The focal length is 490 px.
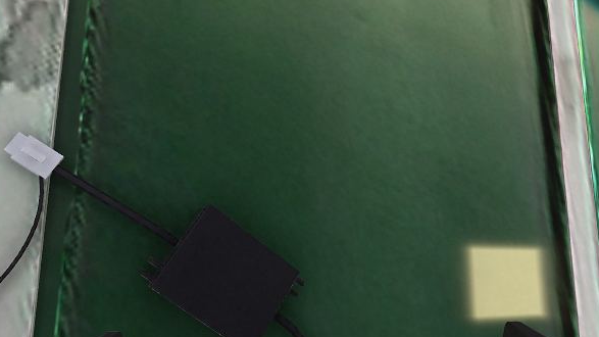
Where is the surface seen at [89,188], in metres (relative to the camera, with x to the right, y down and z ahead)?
(-0.116, 0.011, 0.270)

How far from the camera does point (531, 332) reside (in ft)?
0.317

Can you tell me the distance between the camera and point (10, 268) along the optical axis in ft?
0.815

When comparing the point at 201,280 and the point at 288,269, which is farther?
the point at 288,269

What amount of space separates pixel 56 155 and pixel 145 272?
3.13 inches

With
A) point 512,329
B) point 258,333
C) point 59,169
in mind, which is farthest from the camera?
point 258,333

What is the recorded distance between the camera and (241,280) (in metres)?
0.289

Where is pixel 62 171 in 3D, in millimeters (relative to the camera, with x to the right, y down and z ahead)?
(-129, 1, 266)

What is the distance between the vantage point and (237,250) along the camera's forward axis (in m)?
0.290

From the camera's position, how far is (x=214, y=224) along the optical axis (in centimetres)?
28.6

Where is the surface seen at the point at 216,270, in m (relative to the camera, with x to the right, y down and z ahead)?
(-0.048, 0.059, 0.283)

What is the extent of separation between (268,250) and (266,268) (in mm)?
10

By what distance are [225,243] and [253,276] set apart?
0.027 meters

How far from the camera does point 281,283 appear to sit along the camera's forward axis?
0.300m

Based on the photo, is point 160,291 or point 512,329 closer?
point 512,329

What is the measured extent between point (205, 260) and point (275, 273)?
0.146 ft

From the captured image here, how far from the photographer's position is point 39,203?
0.259m

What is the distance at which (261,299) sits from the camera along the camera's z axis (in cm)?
29.3

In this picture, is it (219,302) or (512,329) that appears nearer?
(512,329)

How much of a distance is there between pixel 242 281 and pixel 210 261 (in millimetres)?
23

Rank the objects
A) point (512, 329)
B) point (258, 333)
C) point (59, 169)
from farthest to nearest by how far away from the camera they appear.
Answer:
1. point (258, 333)
2. point (59, 169)
3. point (512, 329)

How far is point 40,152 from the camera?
262mm

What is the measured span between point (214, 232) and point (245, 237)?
19mm
